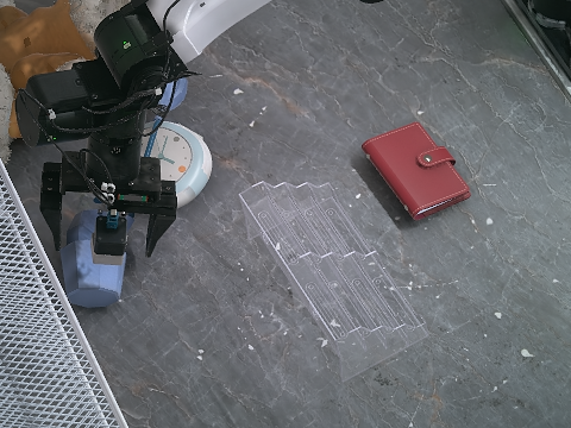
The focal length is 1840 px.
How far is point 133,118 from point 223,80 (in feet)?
0.907

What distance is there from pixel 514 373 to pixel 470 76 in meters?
0.372

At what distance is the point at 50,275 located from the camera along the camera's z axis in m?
1.495

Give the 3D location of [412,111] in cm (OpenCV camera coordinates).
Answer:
(14.1, -11.5, 205.2)

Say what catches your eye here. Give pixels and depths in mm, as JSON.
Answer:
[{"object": "clear acrylic rack", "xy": [338, 251], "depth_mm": 1937}, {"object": "red card holder", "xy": [406, 153], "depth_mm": 1994}]

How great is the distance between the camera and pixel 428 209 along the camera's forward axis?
6.465 feet

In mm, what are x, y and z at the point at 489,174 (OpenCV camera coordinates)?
(222, -43, 2003)

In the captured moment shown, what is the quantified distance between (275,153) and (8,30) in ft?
1.085

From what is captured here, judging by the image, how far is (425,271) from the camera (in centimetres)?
194.6

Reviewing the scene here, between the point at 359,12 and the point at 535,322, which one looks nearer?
the point at 535,322

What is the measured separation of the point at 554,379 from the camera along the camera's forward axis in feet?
6.139

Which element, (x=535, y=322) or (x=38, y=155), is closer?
(x=535, y=322)

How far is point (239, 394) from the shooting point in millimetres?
1886

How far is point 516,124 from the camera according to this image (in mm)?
2034

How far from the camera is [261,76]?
2090 mm

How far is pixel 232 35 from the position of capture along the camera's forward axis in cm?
212.3

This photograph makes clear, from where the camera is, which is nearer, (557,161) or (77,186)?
(77,186)

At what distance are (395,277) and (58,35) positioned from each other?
0.455 metres
